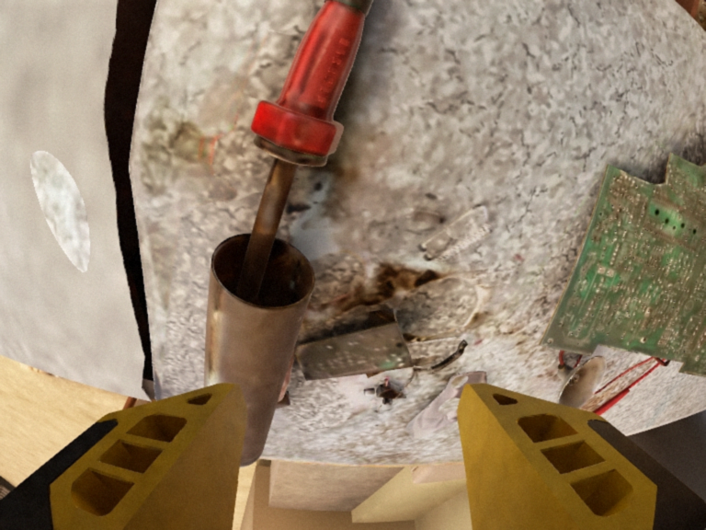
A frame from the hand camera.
Tell me which of the red handled soldering iron seen at <301, 130> and the grey brown rectangular component seen at <375, 344> is more distant from the lens.
Answer: The grey brown rectangular component
At what distance from the camera does the spot at <613, 59> appear? Answer in centimeters.
Answer: Approximately 11.6 centimeters
Along the viewing direction, how far away is the spot at <401, 426>? Answer in centimeters.
Answer: Approximately 28.1 centimeters
Give the depth of the spot at <4, 313> relative to the camera. Answer in centimeters.
Answer: Approximately 17.7 centimeters
Of the spot at <423, 370> and the spot at <239, 220>, which has the smaller depth?
Answer: The spot at <239, 220>
Need depth of the spot at <343, 94> from the camera. Answer in centimeters.
Answer: Approximately 12.6 centimeters
What distance is the spot at <483, 225> from the camera at? Answer in centimeters.
Answer: Approximately 16.7 centimeters
